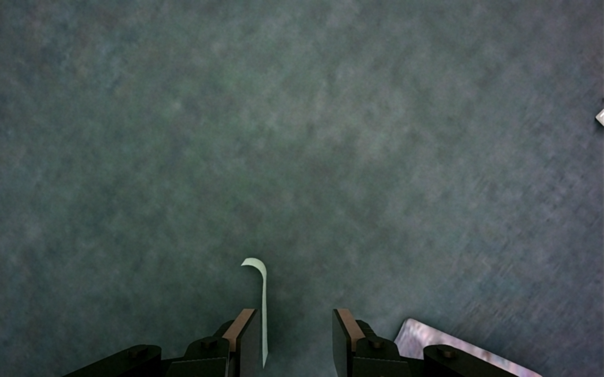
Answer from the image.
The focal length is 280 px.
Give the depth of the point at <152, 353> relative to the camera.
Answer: ~3.1 inches.
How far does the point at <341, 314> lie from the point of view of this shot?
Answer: ~4.6 inches.
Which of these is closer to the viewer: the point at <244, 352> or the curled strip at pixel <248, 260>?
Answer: The point at <244, 352>.
